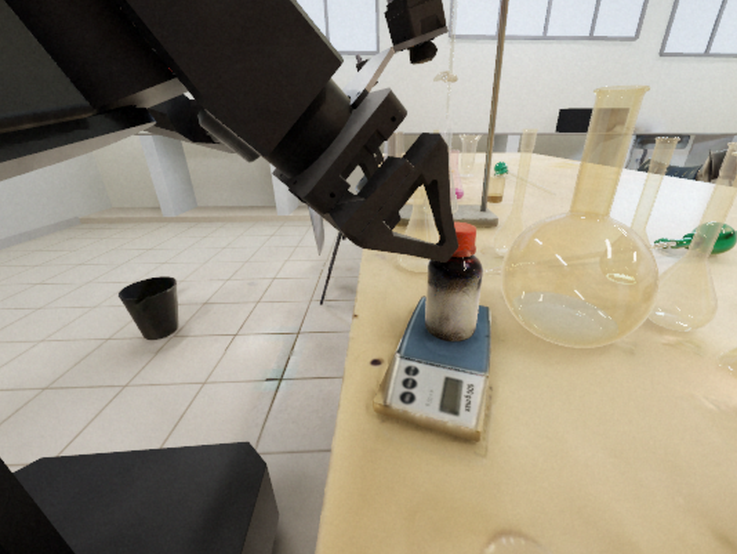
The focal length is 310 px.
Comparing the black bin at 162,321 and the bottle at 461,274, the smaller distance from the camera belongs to the bottle.
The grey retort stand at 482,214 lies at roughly 61.9 centimetres from the camera.
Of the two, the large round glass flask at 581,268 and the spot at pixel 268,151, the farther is the large round glass flask at 581,268.
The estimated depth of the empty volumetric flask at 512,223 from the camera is 44.0 centimetres.
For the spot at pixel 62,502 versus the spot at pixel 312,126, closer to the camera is the spot at pixel 312,126.
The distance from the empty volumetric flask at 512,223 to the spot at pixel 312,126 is 38.5 centimetres.
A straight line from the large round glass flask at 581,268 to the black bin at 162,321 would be 179.3 centimetres long.
